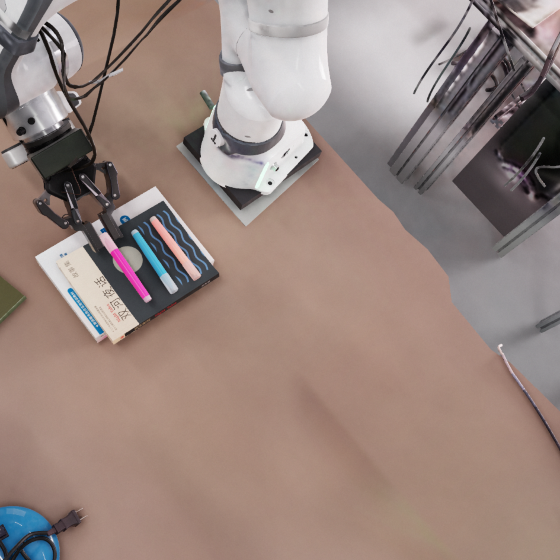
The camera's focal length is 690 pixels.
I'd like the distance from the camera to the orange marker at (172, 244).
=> About 114.7 centimetres
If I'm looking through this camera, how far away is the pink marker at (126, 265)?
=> About 108.0 centimetres
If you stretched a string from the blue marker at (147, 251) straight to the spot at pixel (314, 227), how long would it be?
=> About 32.6 centimetres
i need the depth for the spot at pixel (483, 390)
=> About 124.4 centimetres
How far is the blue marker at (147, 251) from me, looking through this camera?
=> About 113.3 centimetres
